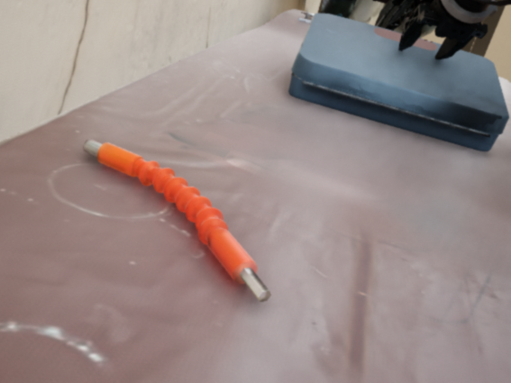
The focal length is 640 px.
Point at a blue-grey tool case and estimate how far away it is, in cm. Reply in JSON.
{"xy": [379, 82], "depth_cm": 72.8}
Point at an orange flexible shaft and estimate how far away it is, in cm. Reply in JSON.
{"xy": [229, 256], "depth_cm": 33.6}
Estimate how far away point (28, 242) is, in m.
0.33
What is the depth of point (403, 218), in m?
0.49
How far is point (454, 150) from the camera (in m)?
0.73
